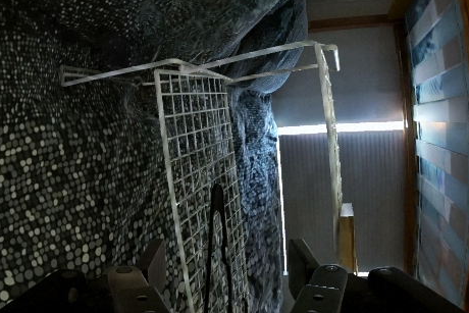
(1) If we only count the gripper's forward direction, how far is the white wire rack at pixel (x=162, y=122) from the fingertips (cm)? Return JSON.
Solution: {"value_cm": 26.1}
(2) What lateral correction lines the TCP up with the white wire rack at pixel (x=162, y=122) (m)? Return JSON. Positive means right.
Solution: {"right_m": -0.073}
